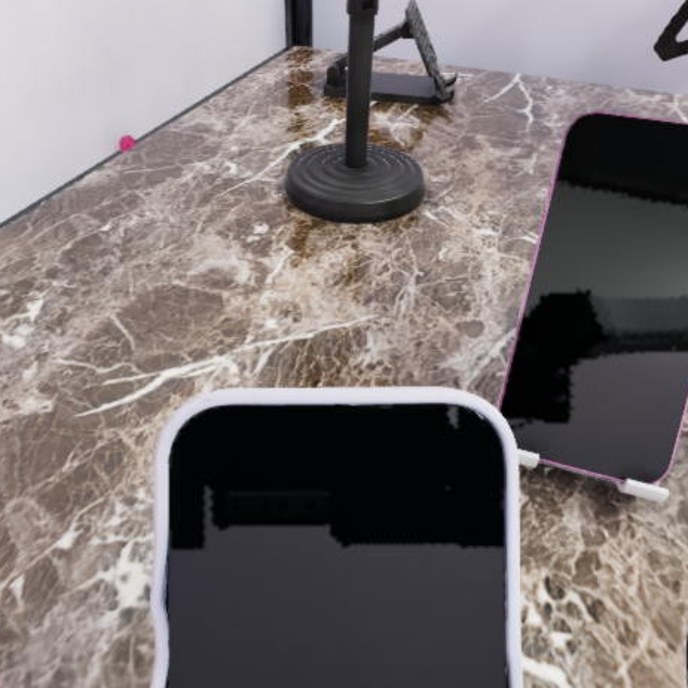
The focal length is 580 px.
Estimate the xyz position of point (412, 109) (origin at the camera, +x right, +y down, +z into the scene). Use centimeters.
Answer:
(7.1, -24.6, 61.4)

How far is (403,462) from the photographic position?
0.398ft

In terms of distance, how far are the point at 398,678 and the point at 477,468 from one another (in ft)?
0.150

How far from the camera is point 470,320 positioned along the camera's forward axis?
350 millimetres

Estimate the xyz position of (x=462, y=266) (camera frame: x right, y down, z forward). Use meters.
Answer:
(0.080, -0.052, 0.393)

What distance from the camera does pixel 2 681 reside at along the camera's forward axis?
0.645 ft

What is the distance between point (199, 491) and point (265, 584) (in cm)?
2.3

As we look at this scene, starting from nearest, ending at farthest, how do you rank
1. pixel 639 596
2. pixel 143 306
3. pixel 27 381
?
pixel 639 596 < pixel 27 381 < pixel 143 306

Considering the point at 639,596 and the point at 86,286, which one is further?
the point at 86,286

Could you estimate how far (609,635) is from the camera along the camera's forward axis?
0.215 meters

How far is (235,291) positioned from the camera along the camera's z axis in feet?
1.197

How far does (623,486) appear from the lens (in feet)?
0.795

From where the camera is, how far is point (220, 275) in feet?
1.238

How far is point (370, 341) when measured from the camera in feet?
1.094

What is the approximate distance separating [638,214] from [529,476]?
12.1cm

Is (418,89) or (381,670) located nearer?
(381,670)

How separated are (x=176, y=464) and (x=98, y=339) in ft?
0.766
